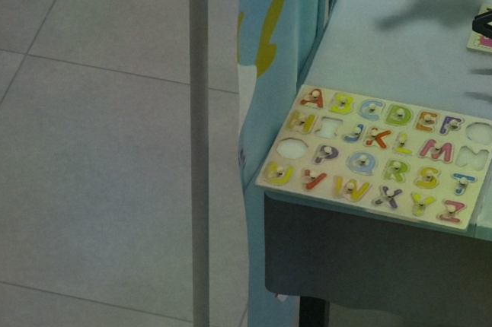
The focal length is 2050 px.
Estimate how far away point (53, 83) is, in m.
4.029
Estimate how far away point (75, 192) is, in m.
3.812
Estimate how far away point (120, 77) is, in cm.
404.2
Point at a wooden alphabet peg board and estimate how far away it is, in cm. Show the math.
Pixel: (477, 157)
Opposite edges: (278, 133), (485, 177)
Size in pixels = √((485 - 278)² + (177 - 133)²) = 212 px
True size ≈ 29.1 cm
Depth = focal length × true size / size in pixels = 2050 × 29.1 / 212 = 281.4 cm
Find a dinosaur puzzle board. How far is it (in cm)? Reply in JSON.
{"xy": [471, 45], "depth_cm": 296.2}
